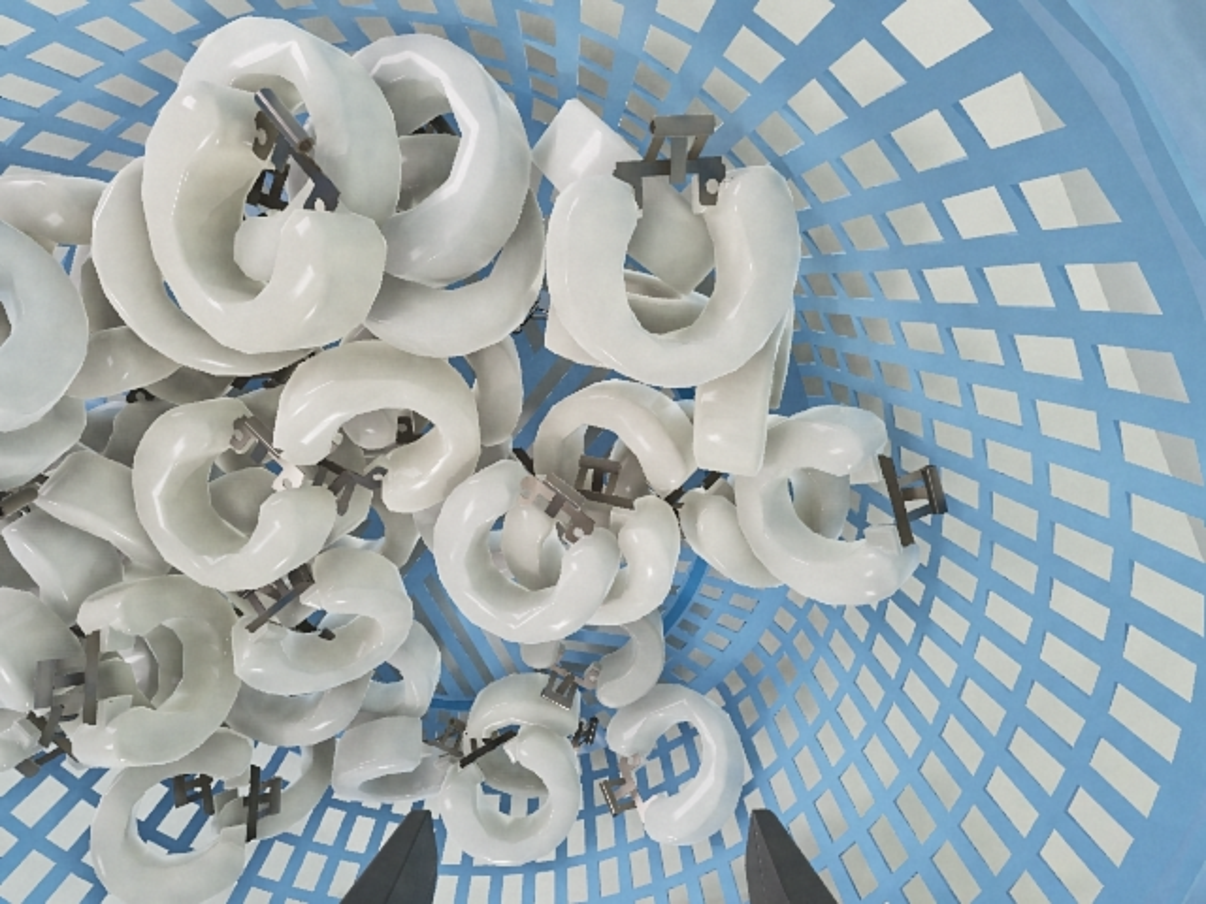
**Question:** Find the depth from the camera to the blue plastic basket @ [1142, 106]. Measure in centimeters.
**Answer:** 5.2 centimeters

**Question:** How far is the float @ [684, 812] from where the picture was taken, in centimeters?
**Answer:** 17.1 centimeters

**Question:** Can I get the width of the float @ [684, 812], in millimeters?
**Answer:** 37 millimeters

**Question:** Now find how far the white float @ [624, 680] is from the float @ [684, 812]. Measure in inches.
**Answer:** 1.4 inches

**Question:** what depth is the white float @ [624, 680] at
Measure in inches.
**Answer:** 7.3 inches

